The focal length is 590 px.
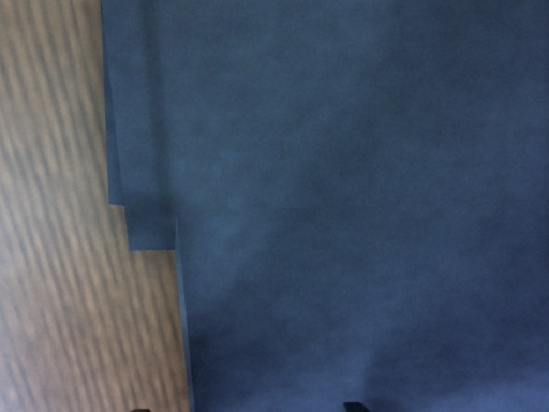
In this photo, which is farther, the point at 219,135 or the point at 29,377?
the point at 29,377

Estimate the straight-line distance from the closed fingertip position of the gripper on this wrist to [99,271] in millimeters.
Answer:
36

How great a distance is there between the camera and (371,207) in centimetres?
8.4

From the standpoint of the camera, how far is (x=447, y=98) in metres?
0.08

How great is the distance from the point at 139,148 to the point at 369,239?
3.5 cm

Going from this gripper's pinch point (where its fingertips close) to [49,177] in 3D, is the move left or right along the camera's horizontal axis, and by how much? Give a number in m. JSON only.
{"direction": "left", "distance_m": 0.030}

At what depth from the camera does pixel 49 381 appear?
105 millimetres

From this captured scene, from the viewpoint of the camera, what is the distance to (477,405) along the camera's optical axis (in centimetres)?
10.1

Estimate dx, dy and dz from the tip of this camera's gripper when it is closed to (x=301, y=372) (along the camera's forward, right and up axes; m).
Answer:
(0.001, 0.009, 0.010)

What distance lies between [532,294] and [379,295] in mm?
24

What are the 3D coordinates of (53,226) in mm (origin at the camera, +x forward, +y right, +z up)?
(94, -35, -3)

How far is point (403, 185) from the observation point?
8.3 centimetres

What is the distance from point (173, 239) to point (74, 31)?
0.03 m

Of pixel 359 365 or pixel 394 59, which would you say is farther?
pixel 359 365

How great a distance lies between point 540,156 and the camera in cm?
8.2

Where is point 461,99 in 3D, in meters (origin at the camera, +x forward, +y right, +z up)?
(0.078, 0.025, 0.014)

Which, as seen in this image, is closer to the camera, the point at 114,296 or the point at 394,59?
the point at 394,59

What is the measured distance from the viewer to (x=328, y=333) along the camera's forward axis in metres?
0.09

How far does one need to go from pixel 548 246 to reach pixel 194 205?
2.04 inches

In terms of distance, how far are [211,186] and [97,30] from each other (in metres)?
0.03

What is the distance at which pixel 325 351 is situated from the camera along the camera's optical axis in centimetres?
9.5

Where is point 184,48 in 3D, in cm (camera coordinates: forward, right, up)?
(7.5, -1.1, 2.0)

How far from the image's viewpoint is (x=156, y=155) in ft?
0.26
